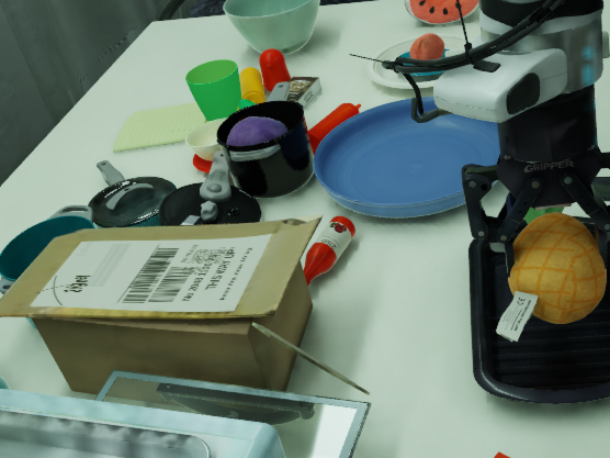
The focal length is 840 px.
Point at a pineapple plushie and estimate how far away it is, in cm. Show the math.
Location: (544, 260)
Edge pixels: (511, 269), (605, 287)
Size in the image = √((605 − 511)² + (287 − 269)²) = 96 px
Physical size ≈ 7.9 cm
Depth = focal length × physical size / size in the image = 840 × 7.9 / 96 = 69.1 cm
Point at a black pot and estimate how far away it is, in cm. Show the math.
Location: (249, 167)
Edge pixels: (226, 162), (307, 128)
Size in the image = √((307 − 226)² + (162 − 128)²) = 88 px
Physical size ≈ 10.9 cm
Depth = focal length × physical size / size in the image = 840 × 10.9 / 88 = 104.0 cm
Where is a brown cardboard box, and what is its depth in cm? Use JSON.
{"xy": [247, 277], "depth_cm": 75.5}
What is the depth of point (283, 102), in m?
1.096
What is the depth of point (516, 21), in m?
0.581
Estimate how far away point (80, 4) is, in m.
1.889
